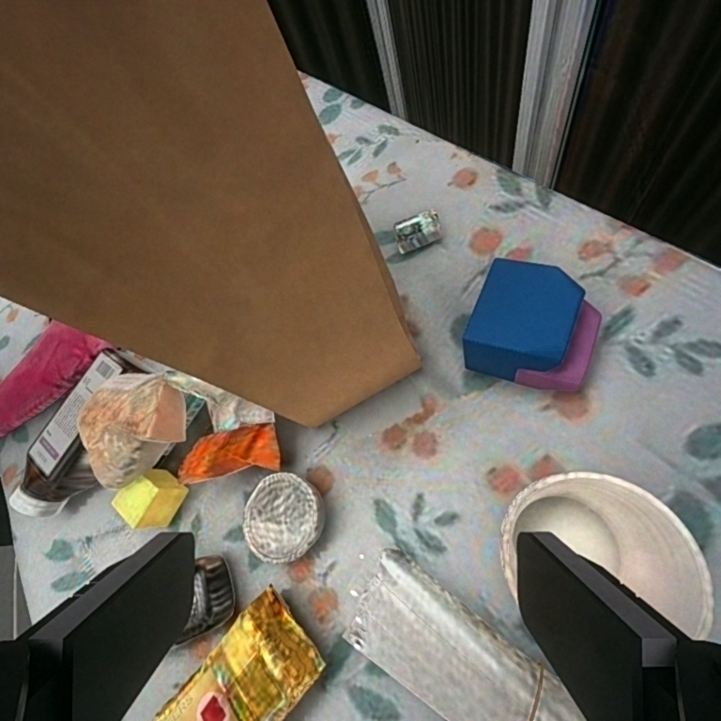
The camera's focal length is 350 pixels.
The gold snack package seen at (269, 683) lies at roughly 7.9 in from the camera.
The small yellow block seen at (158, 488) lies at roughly 10.9 in from the camera.
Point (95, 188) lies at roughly 3.9 in from the camera.
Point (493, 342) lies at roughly 8.6 in from the camera.
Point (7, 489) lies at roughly 14.7 in from the camera.
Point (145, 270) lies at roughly 4.8 in from the camera.
